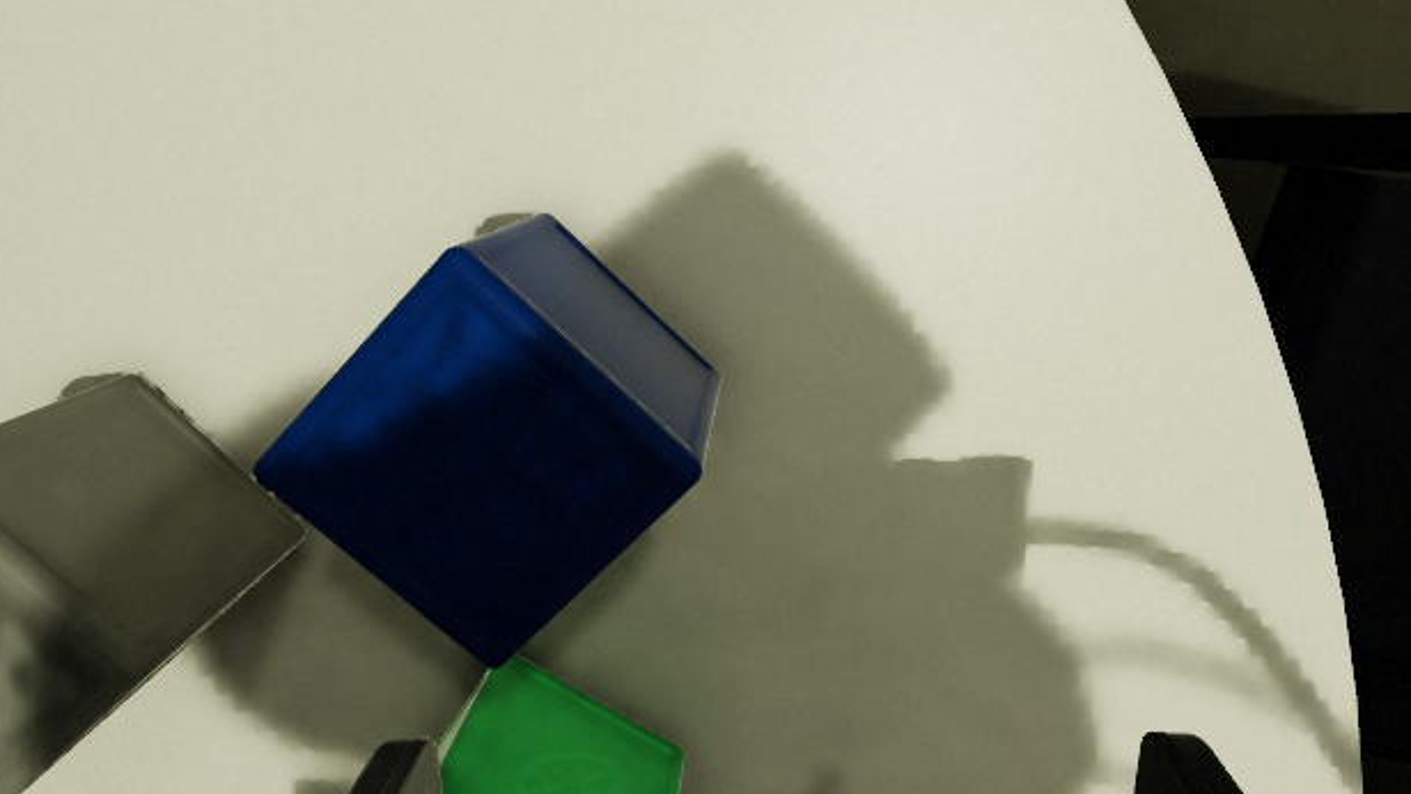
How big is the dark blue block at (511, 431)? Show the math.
Actual size ≈ 6.9 cm
Opposite edges: (378, 580), (636, 294)
Apparent size = √((636 − 378)² + (580 − 294)²) = 385 px
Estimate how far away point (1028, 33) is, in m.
0.160
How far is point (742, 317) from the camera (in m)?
0.175
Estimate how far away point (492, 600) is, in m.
0.134
